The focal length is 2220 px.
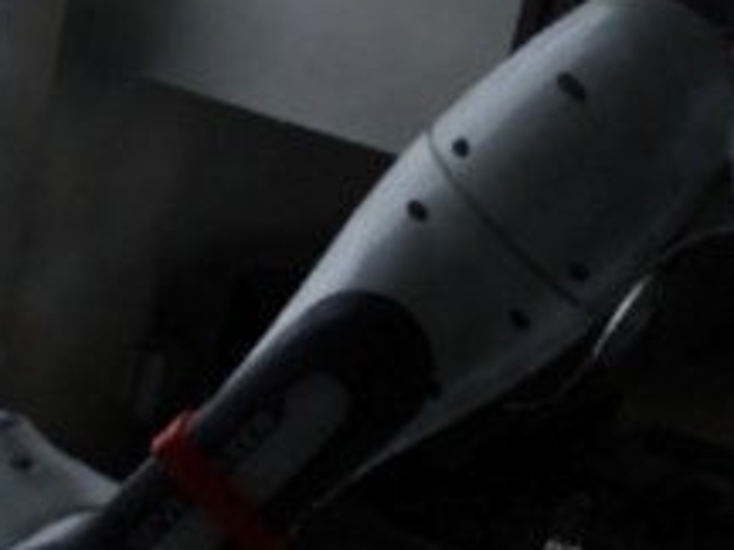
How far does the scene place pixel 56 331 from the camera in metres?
1.679

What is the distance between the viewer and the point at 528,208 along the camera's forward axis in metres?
0.889

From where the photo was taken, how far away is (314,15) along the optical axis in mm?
1484

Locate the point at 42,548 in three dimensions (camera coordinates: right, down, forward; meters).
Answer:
(-0.133, 0.112, 0.901)

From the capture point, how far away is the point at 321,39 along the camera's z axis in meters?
1.483

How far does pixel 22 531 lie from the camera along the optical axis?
1002 millimetres

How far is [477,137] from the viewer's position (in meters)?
0.903

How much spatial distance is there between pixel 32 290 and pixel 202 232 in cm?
24.3

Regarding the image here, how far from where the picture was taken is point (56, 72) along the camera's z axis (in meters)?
1.575

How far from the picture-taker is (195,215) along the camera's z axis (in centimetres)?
182.4

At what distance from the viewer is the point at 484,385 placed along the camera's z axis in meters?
0.914

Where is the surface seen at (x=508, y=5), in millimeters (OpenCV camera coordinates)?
(89, -172, 1424)

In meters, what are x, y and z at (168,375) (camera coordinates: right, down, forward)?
(-0.161, 0.081, 1.787)

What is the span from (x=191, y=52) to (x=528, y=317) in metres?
0.671
